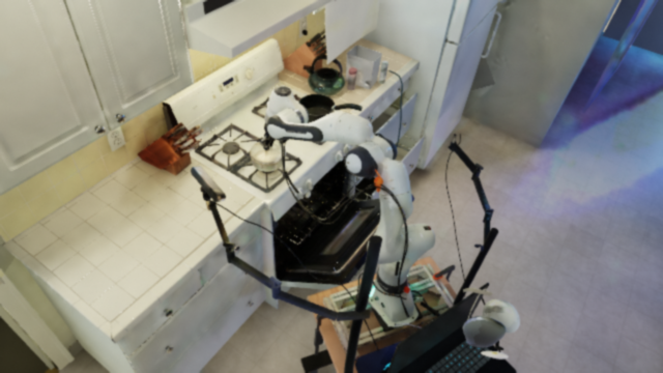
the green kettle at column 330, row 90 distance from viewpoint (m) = 2.49
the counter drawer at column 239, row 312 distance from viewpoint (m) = 2.34
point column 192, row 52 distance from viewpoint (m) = 2.10
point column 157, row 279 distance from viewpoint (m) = 1.68
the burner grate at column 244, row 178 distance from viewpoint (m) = 2.07
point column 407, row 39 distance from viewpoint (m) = 2.83
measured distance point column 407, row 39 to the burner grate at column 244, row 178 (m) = 1.44
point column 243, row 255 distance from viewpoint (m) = 2.09
